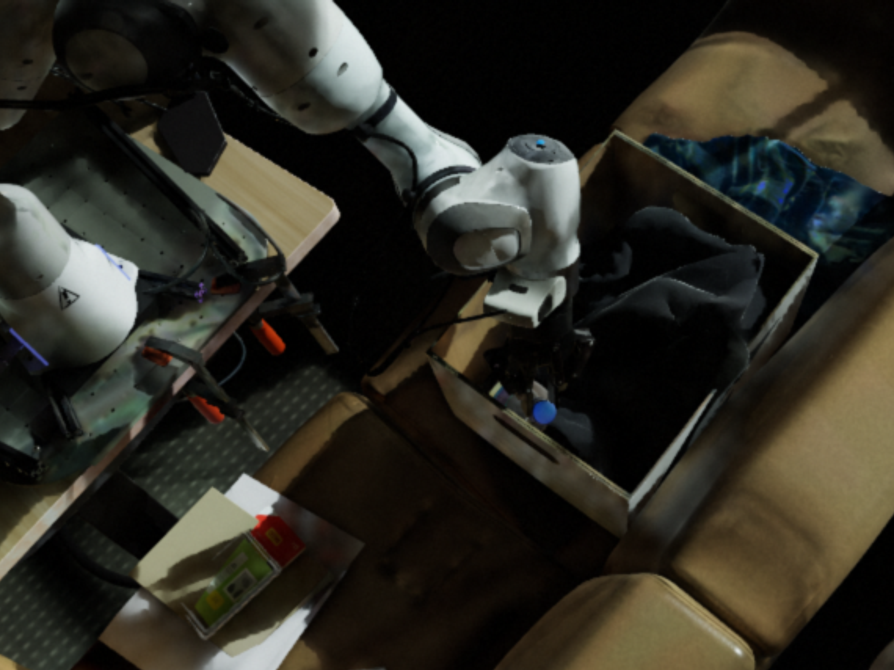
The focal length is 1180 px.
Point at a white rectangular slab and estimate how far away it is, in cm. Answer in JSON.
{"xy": [174, 647], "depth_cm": 155.4}
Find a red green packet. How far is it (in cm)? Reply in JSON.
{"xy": [273, 538], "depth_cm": 160.5}
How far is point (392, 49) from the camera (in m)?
2.707
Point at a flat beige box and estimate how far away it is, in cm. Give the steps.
Pixel: (170, 576)
Endpoints: (165, 605), (242, 508)
Apparent size = √((242 - 165)² + (605 - 508)²) = 124 px
Actual size ≈ 16.3 cm
Distance = focal length × actual size / apparent size = 1180 × 16.3 / 124 = 155.1 cm
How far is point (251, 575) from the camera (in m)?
1.582
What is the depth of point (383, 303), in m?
2.390
